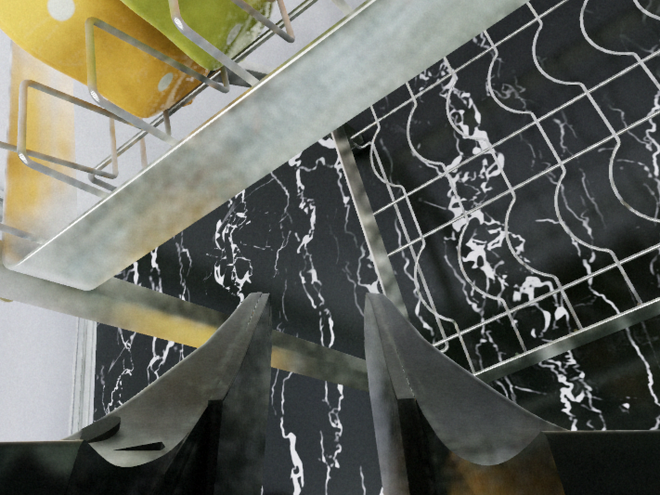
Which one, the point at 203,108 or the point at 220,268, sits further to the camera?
the point at 203,108

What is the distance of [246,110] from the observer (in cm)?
15.4

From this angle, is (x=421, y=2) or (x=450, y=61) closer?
(x=421, y=2)

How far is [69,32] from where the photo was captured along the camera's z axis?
158 mm

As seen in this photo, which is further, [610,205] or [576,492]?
[610,205]

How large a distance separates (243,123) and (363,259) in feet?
1.373

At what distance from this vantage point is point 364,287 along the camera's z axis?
0.562m

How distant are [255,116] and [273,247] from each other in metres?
0.485

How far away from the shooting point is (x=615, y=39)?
496 millimetres

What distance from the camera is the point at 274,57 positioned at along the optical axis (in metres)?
0.665

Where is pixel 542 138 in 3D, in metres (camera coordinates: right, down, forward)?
(0.174, -0.089, 0.506)

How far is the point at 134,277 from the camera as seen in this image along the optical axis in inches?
29.80

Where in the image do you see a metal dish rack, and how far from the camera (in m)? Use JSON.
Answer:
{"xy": [61, 258], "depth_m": 0.190}

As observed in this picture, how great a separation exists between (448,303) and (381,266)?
0.075m

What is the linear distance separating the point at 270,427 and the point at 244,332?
481mm

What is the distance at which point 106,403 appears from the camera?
0.715 meters

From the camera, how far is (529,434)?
72 mm

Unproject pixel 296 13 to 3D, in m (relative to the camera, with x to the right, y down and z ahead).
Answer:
(-0.011, -0.078, 0.200)
